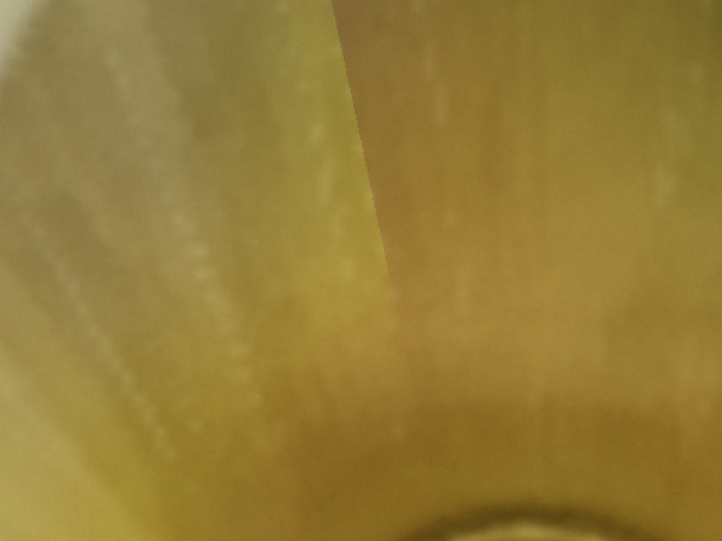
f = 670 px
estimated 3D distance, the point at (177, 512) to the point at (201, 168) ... 46 mm
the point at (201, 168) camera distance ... 81 mm
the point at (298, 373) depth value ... 104 mm
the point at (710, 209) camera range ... 82 mm
